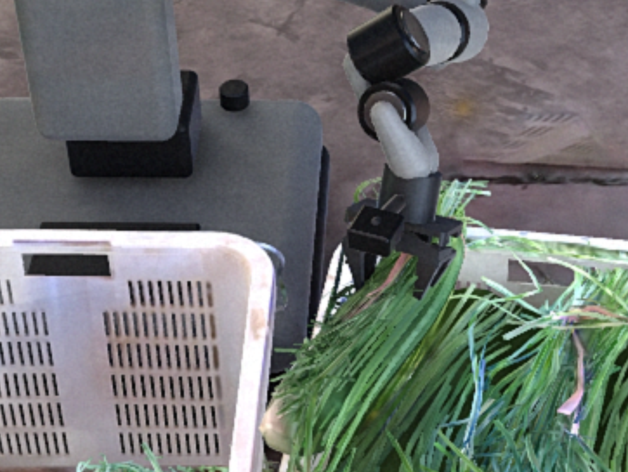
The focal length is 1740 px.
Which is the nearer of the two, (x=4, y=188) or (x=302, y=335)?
(x=302, y=335)

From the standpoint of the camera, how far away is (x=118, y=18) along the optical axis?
1.947 metres

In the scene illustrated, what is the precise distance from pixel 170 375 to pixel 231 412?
8.7 cm

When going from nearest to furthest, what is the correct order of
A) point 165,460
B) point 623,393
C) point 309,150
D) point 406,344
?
point 406,344, point 623,393, point 165,460, point 309,150

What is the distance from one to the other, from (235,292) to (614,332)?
42.3 centimetres

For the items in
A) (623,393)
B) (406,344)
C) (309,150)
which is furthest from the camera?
(309,150)

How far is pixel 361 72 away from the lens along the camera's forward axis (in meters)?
1.623

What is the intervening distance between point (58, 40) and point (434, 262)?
1.917ft

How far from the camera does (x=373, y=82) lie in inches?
64.17

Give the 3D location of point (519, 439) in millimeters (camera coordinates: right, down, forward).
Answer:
(198, 196, 1674)

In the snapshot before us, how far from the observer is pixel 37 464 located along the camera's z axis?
2.139 metres

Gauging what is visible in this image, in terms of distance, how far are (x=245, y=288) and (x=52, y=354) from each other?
0.882 feet

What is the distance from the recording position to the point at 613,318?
5.963 ft

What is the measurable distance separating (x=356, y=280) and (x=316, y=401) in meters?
0.195

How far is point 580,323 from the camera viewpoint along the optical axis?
5.975 ft

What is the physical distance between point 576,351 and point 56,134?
0.680 metres

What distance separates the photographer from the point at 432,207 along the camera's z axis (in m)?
1.646

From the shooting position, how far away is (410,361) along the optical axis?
1.883m

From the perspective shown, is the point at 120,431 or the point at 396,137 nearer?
the point at 396,137

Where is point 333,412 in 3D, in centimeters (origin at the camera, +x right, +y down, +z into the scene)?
(1.7, 15.3, 152.1)

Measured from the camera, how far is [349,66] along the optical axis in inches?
64.72

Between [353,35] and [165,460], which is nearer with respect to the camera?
[353,35]

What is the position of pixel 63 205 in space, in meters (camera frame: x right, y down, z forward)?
(-0.317, -0.039, 2.217)
